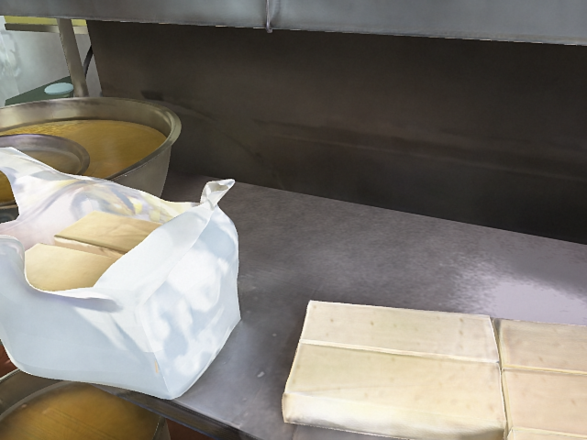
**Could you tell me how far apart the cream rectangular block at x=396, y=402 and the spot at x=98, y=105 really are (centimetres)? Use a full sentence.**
The 3D distance between the cream rectangular block at x=396, y=402 and the spot at x=98, y=105 comes to 89.0 cm.

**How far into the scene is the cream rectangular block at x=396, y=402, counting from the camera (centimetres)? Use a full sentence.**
Looking through the camera, the cream rectangular block at x=396, y=402 is about 53.0 cm away.

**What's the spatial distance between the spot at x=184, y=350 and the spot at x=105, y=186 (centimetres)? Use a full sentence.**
A straight line from the spot at x=184, y=350 to the spot at x=105, y=186 would be 27.4 cm long.

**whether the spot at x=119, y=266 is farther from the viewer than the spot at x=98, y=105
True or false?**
False.

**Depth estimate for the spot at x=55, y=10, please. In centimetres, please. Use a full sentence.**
Relative to the camera, the spot at x=55, y=10 sits at a depth of 40.9 cm.

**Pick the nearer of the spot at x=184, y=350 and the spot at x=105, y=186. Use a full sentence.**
Comparing how far the spot at x=184, y=350 and the spot at x=105, y=186 are from the camera, the nearer is the spot at x=184, y=350.

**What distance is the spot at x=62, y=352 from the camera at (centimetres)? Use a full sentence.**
From the lens, the spot at x=62, y=352 is about 60.4 cm away.

